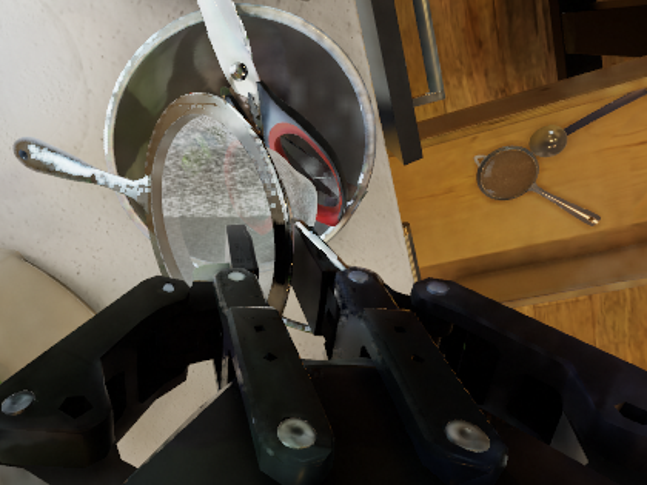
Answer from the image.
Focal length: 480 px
Which is closer to where the photo was taken from, the surface at (x=566, y=119) or the conical strainer at (x=210, y=167)?
a) the conical strainer at (x=210, y=167) b) the surface at (x=566, y=119)

a)

Quick one: depth of the surface at (x=618, y=413)?
a) 21.0 cm b) 10.2 cm c) 4.9 cm

b)

What's the additional depth of the surface at (x=564, y=177) compared with the surface at (x=110, y=114)?
a) 46.8 cm b) 78.2 cm c) 130.5 cm

a)

Between the surface at (x=502, y=8) and the surface at (x=271, y=33), which is further from where the shot was taken?
a) the surface at (x=271, y=33) b) the surface at (x=502, y=8)

b)

What's the range from the camera to the surface at (x=8, y=37)?
a) 12.9 cm b) 35.5 cm c) 21.4 cm d) 58.9 cm

b)

